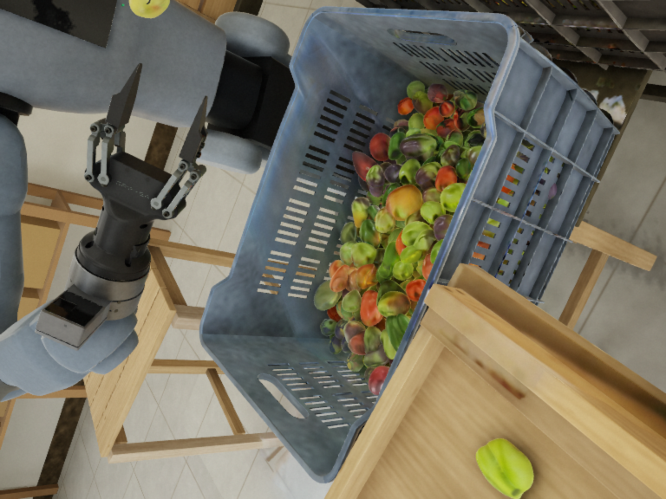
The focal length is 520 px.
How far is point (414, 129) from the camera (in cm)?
89.2
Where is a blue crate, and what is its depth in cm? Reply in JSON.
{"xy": [235, 317], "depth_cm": 92.3}
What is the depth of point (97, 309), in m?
0.50
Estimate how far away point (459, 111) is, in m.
0.85
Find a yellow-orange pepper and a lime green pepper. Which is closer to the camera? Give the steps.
Yellow-orange pepper: pixel (407, 199), depth: about 84.2 cm
Lime green pepper: pixel (514, 464), depth: about 43.5 cm
Comparison: 43.5 < 84.2
Answer: lime green pepper
